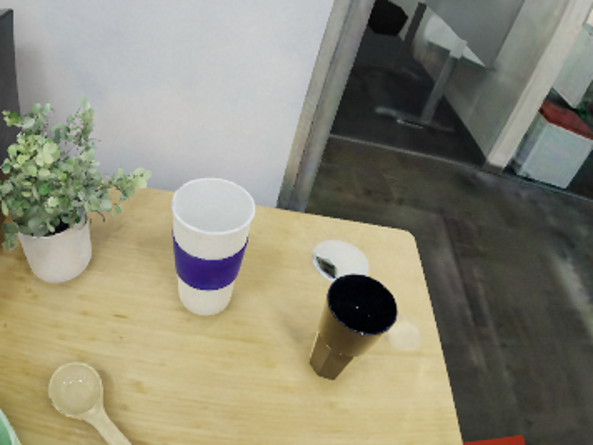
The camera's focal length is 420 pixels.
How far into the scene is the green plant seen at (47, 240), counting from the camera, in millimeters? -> Close to 436 mm.
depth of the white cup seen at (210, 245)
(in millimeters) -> Estimated at 412 mm.
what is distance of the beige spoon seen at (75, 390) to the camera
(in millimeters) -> 397 mm, roughly.
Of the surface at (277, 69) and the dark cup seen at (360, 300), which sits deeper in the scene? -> The surface at (277, 69), I'd say.
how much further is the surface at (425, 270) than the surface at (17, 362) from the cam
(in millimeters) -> 1452 mm farther.
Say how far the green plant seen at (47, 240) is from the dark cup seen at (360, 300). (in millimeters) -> My estimate is 375 mm.
